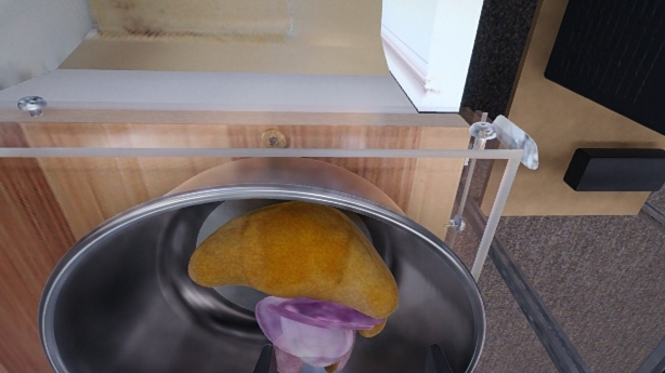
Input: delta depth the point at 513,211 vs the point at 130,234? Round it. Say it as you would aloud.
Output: forty-eight centimetres
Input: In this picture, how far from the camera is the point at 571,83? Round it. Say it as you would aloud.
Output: forty centimetres
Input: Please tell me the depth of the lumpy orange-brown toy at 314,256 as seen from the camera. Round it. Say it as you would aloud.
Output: ten centimetres
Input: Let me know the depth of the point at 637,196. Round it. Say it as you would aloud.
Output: fifty-seven centimetres
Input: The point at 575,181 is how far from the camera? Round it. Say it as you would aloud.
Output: fifty-two centimetres
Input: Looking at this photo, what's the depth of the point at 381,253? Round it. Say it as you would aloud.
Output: thirteen centimetres
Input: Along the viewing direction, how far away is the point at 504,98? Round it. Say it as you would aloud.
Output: sixty-five centimetres
